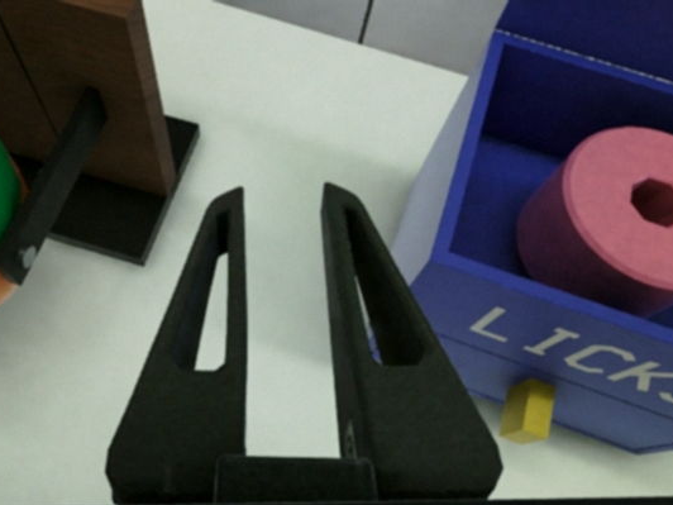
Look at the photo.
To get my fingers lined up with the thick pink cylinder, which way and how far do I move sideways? Roughly 146 mm to the right.
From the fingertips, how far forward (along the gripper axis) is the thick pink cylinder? 54 mm along the approach axis.
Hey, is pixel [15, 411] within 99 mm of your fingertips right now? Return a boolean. false
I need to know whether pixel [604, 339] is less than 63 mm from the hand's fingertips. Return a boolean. false
